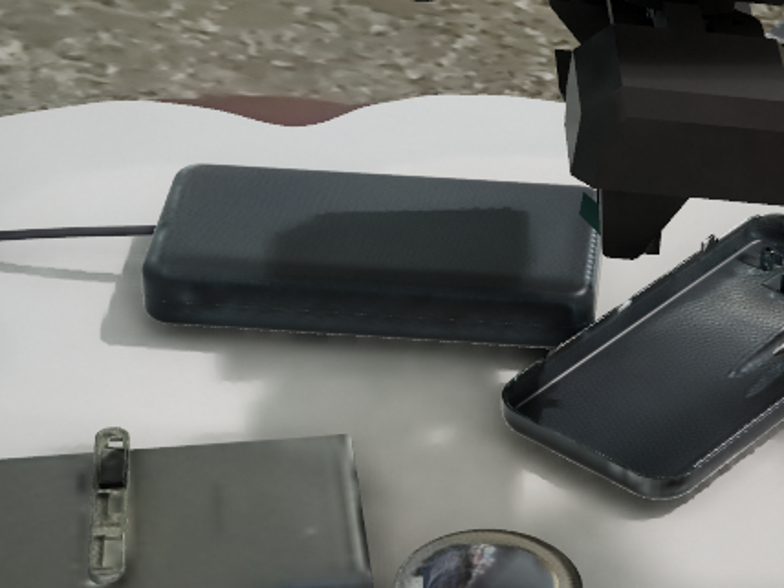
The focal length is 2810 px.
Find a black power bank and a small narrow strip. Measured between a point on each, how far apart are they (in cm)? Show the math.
Black power bank: pixel (477, 294), depth ≈ 85.8 cm
Small narrow strip: pixel (108, 524), depth ≈ 77.5 cm
Gap across the image ≈ 12.2 cm
Depth gap = 85.8 − 77.5 = 8.3 cm
Distance = √(gap across the image² + depth gap²) = √(12.2² + 8.3²) = 14.8 cm
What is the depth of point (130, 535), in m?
0.774
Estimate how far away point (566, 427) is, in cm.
83.2
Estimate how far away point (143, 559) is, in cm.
76.6
